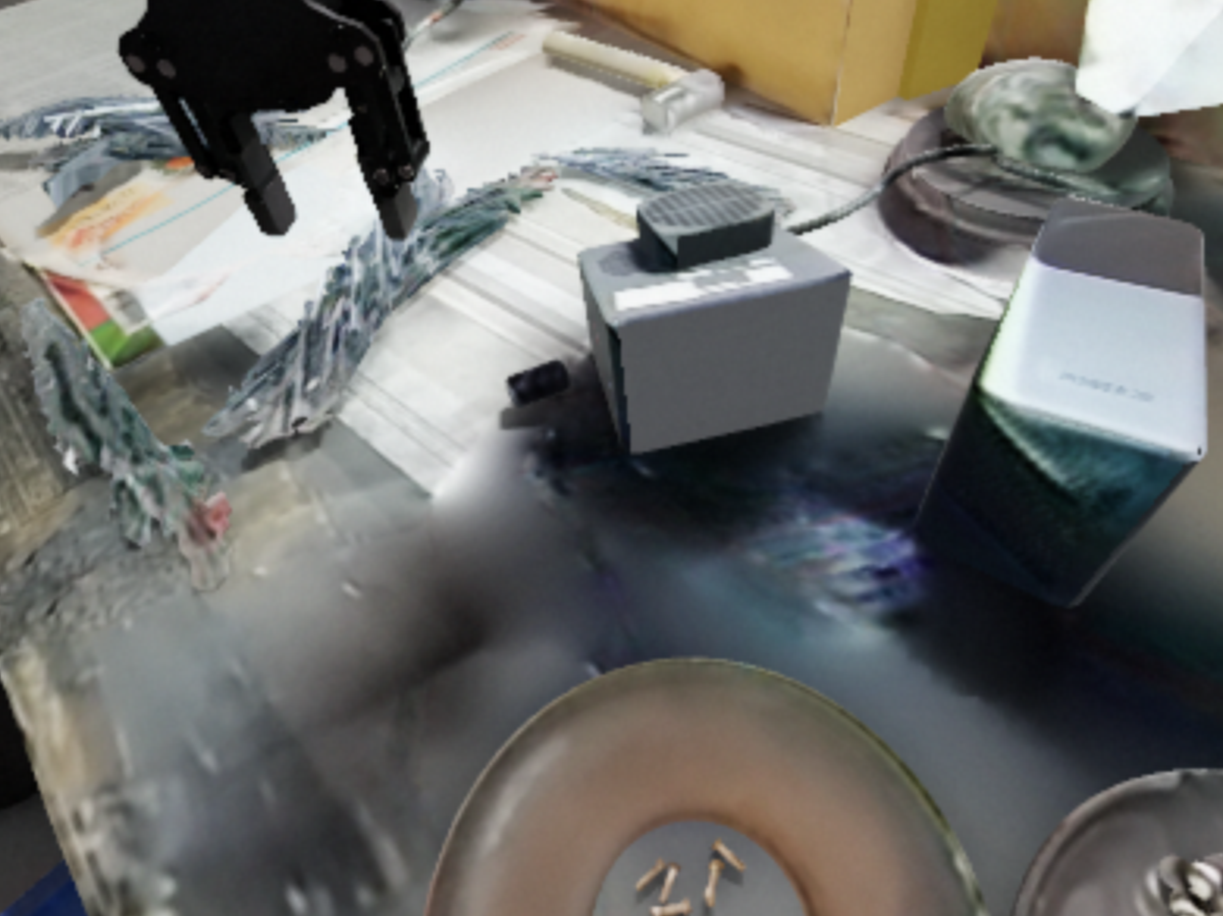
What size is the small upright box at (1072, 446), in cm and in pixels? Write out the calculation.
Physical size ~ 12.4 cm
Edge pixels: (1010, 582), (1178, 220)
Size in the image = sqrt((1178 - 1010)**2 + (582 - 220)**2) = 399 px
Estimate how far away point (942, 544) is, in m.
0.216
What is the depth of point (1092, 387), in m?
0.171
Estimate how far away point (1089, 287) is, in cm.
20.2
